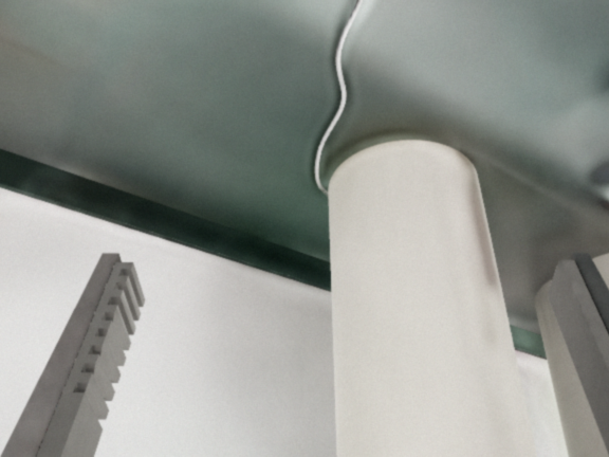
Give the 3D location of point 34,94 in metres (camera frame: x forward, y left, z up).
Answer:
(0.942, 0.432, 0.214)

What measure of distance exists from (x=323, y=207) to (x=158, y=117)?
38.0cm

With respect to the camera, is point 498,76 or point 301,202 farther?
point 301,202

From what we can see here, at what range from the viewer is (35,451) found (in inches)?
3.63

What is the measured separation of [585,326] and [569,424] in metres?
1.36

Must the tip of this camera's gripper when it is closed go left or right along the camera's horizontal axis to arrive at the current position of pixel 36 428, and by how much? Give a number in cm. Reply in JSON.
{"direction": "left", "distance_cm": 5.2}

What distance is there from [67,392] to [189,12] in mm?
784

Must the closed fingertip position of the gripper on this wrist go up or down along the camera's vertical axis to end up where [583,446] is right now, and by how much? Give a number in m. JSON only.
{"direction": "down", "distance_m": 0.464}

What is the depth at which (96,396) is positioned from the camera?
4.15 inches

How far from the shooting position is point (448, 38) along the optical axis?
2.708 ft

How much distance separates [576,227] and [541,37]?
554mm

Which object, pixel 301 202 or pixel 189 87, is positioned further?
pixel 301 202

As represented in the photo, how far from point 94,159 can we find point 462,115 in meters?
0.66

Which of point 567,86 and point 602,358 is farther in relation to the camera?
point 567,86

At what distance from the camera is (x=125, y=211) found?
1.13m

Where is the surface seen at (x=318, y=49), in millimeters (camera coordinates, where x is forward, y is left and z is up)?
(849, -21, 265)

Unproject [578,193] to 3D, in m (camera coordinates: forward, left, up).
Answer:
(1.124, -0.548, 0.071)

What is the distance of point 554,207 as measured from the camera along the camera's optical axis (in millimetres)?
1168

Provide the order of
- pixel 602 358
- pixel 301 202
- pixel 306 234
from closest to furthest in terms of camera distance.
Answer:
pixel 602 358, pixel 301 202, pixel 306 234

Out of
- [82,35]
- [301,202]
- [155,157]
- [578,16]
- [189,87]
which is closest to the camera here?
[578,16]

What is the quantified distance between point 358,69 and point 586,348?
2.674 ft

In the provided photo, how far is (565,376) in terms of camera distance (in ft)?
4.31

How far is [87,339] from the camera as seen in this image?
0.358 ft

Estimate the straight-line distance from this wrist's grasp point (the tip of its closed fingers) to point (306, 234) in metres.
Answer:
1.14

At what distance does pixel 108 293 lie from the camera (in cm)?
11.8

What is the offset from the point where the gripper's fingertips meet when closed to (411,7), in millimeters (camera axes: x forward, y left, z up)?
(657, -139, 314)

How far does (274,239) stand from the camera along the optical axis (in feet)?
4.24
